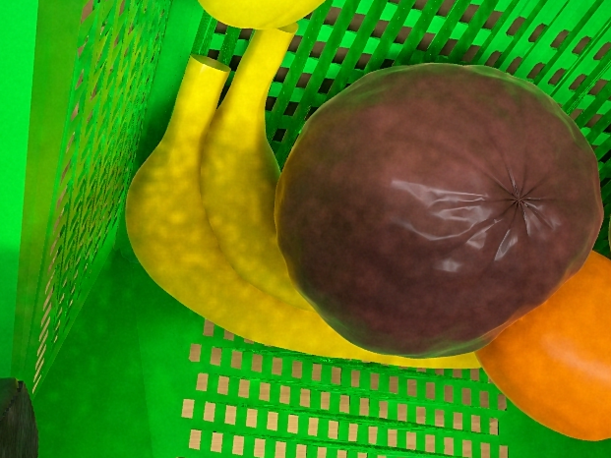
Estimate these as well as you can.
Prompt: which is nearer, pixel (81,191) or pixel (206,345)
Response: Pixel (81,191).

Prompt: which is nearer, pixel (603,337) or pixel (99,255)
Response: Pixel (603,337).

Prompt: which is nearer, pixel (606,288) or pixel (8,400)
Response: Pixel (8,400).

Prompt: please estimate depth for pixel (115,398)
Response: About 0.270 m.

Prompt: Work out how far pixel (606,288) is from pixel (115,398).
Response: About 0.161 m.

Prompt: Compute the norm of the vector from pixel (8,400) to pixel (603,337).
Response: About 0.163 m.

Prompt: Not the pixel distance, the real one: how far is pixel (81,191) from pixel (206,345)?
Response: About 0.129 m.

